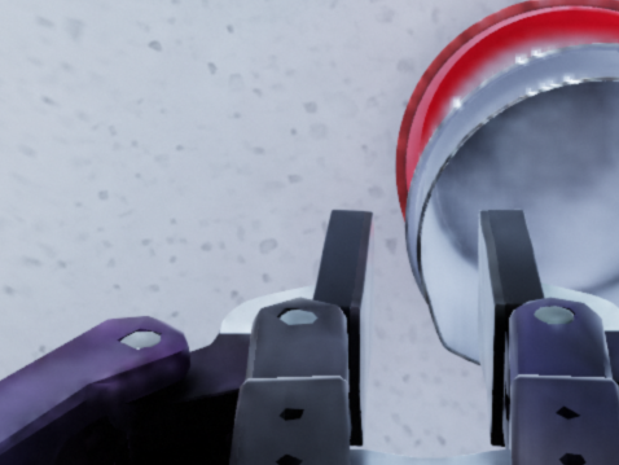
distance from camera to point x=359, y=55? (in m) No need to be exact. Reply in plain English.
Point x=359, y=55 lies at roughly 0.28 meters from the camera.
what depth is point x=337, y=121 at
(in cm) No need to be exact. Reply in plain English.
From where the picture was taken, point x=337, y=121 is about 28 centimeters away.
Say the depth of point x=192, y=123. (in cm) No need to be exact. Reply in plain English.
The distance from the camera to point x=192, y=123 is 30 centimeters.
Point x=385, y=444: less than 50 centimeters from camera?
yes
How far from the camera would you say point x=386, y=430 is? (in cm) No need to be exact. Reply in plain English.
Looking through the camera, point x=386, y=430 is about 29 centimeters away.
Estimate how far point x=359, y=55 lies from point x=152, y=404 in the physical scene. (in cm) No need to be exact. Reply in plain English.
Between point x=152, y=404 and point x=359, y=55, the distance is 14 centimeters.
